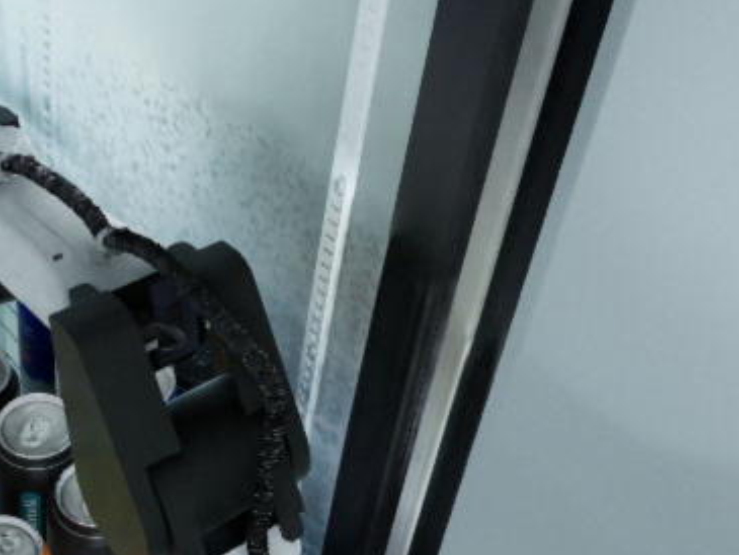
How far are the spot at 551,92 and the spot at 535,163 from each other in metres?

0.044 metres.

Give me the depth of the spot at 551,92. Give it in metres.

0.706 metres.

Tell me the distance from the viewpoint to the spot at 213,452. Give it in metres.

0.624 metres.

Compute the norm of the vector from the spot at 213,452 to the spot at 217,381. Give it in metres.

0.043 metres.

